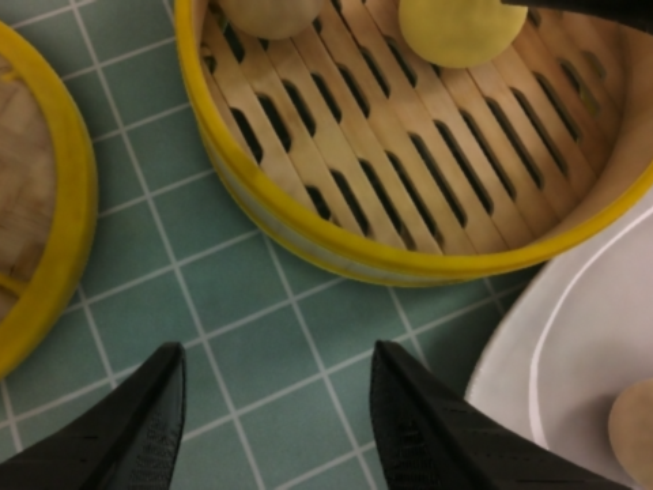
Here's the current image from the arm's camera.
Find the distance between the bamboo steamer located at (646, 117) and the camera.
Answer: 21.2 centimeters
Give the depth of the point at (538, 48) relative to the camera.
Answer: 23.1 centimeters
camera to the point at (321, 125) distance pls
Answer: 21.1 centimeters
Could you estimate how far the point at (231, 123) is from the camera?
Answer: 20.6 centimeters
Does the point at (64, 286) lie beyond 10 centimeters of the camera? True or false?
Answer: true
